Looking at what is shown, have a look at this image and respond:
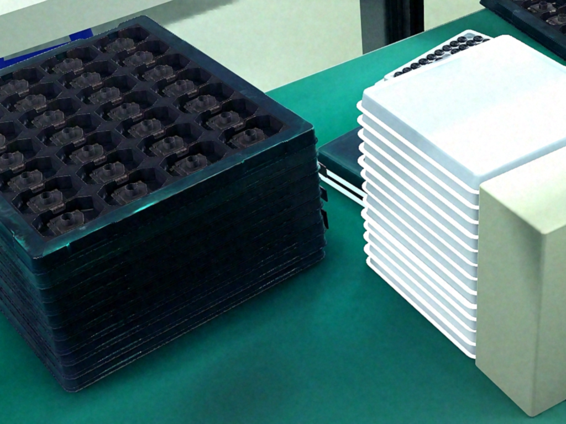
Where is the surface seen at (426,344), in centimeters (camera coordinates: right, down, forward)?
(16.3, 15.1, 124.8)

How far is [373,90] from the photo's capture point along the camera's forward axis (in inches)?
48.33

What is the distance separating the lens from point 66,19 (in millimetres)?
563

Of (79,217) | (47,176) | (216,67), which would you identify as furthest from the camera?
(216,67)

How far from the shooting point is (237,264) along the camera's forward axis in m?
1.298

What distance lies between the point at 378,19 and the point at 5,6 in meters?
1.872

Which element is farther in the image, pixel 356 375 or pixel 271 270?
pixel 271 270

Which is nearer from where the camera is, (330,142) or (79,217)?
(79,217)

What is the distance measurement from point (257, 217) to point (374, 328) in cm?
18.7

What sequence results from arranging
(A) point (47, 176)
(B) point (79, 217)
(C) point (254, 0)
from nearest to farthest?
(B) point (79, 217), (A) point (47, 176), (C) point (254, 0)

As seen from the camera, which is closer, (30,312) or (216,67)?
(30,312)

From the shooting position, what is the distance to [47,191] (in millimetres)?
1221

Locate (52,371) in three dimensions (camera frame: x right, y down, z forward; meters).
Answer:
(-0.263, 0.182, 1.260)

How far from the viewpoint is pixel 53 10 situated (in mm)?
557

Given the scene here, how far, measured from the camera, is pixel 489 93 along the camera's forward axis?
1.202 metres

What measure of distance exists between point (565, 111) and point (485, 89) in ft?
0.310

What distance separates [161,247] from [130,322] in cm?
9.8

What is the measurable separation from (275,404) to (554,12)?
37.07 inches

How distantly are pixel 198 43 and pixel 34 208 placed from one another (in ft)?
7.558

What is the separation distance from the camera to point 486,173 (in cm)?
108.4

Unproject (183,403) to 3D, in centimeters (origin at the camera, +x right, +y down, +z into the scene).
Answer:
(-10.9, 21.0, 120.9)

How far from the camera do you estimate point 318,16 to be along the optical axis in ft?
11.601

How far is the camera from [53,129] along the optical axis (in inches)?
52.53
